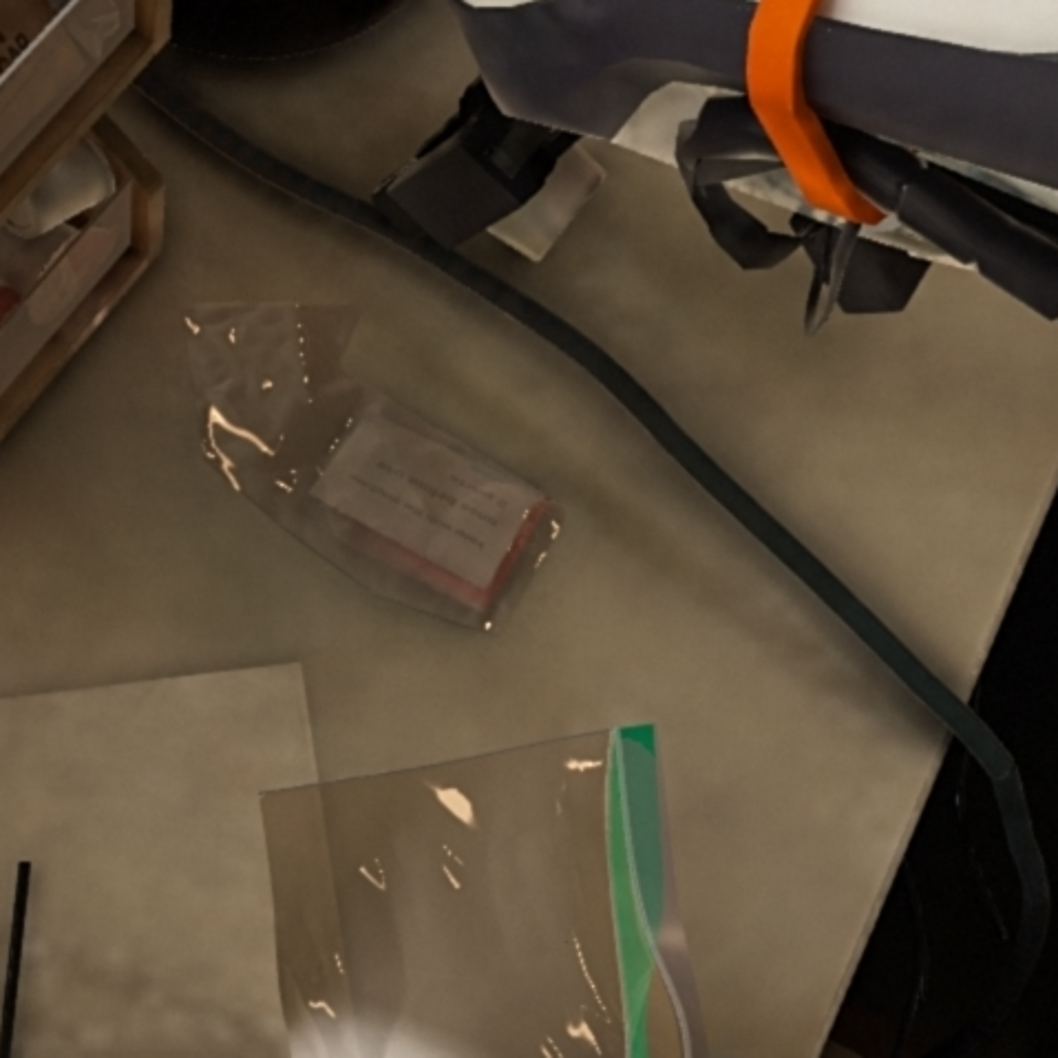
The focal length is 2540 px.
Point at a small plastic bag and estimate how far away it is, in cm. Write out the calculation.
Location: (323, 451)
Opposite edges: (192, 302), (524, 591)
Size in the image = √((524 − 192)² + (591 − 302)²) = 440 px
Real size ≈ 13.7 cm
Depth = focal length × real size / size in the image = 2540 × 13.7 / 440 = 79.1 cm
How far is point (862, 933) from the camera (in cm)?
76.6
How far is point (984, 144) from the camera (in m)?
0.411
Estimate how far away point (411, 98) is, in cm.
87.8
